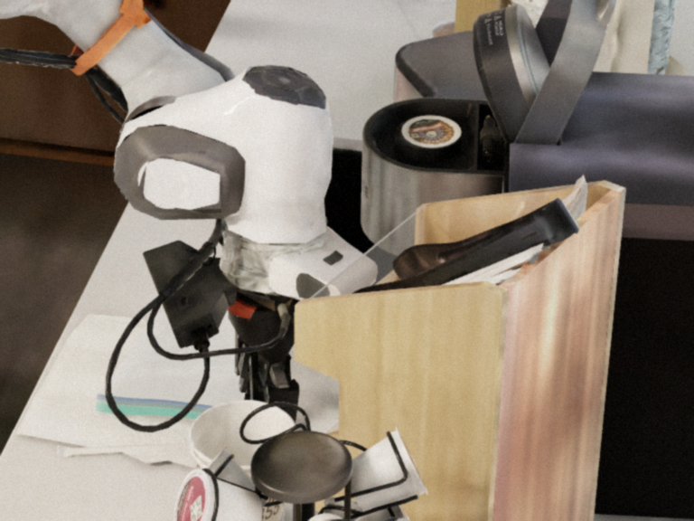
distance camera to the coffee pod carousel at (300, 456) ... 1.5m.
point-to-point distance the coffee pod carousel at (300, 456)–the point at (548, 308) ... 0.2m.
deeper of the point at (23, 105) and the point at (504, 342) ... The point at (23, 105).
